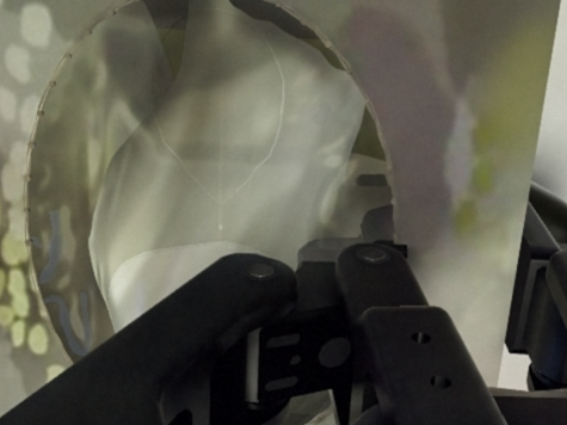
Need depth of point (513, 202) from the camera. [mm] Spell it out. One hundred thirty-one millimetres.
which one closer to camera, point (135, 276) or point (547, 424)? Point (547, 424).
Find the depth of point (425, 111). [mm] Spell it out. One hundred twenty-five millimetres.
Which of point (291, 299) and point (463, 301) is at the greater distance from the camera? Point (463, 301).
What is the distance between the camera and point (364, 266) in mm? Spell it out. One hundred twenty-two millimetres.
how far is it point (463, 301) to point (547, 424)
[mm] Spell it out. Forty-seven millimetres.
